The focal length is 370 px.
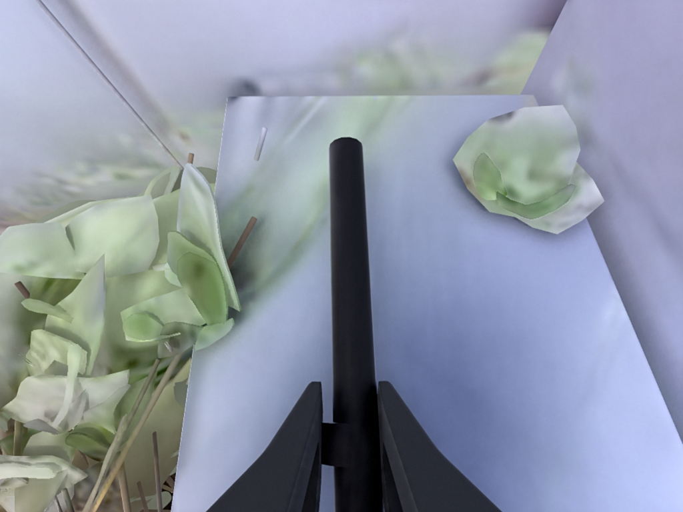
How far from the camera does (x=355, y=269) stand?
10.9 cm

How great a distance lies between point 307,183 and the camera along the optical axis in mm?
194

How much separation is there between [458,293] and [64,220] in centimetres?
26.6

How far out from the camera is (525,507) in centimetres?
12.8

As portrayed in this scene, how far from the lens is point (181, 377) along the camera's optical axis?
22.6cm

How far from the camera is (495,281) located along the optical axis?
0.167 meters

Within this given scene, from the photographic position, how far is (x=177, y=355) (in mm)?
168

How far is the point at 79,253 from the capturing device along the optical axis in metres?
0.192

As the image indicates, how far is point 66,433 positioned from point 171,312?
0.274ft

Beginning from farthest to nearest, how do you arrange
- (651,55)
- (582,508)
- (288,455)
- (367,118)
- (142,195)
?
(142,195) → (367,118) → (651,55) → (582,508) → (288,455)

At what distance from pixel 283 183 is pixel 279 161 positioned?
16 mm

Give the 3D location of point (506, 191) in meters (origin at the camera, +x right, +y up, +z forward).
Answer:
(0.077, 0.030, 0.172)

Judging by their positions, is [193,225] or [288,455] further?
[193,225]

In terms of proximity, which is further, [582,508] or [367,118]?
[367,118]

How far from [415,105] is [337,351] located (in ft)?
0.564

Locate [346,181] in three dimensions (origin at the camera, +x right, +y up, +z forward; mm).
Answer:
(2, 25, 121)

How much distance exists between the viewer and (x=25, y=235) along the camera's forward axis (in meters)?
0.182
